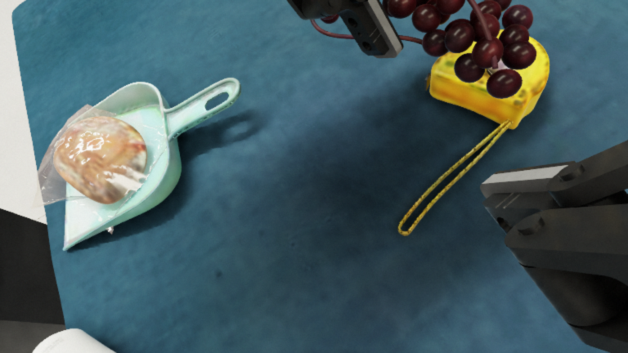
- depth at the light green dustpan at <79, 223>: 0.35 m
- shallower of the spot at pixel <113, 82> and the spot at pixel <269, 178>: The spot at pixel <269, 178>
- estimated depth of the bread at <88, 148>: 0.33 m
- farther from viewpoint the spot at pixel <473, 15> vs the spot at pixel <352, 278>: The spot at pixel <352, 278>
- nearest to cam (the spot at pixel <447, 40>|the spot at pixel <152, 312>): The spot at pixel <447, 40>
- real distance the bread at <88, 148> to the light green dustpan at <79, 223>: 0.07 m
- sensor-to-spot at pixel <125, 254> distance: 0.32 m
